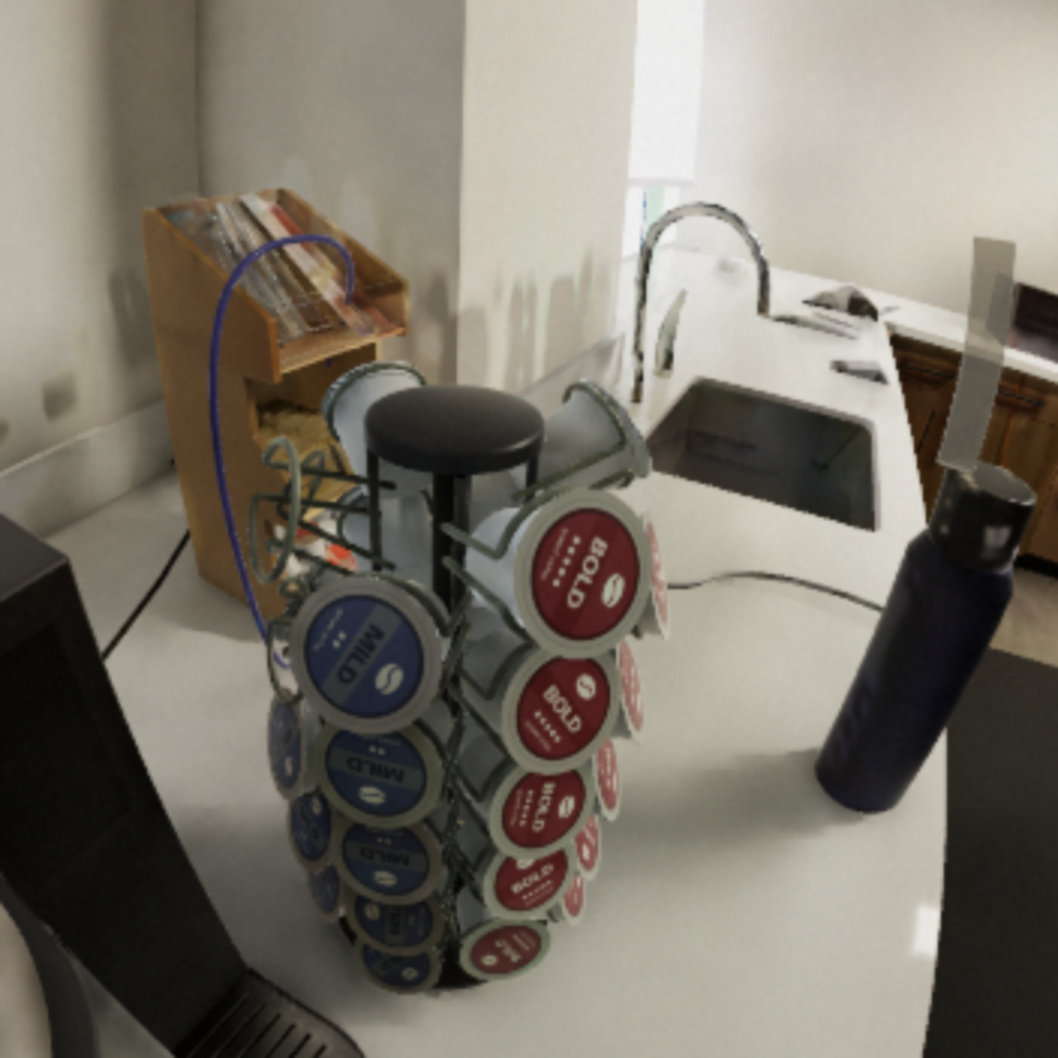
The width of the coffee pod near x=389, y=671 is 4.9 centimeters.
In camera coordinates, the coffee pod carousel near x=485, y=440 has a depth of 22.6 centimeters.
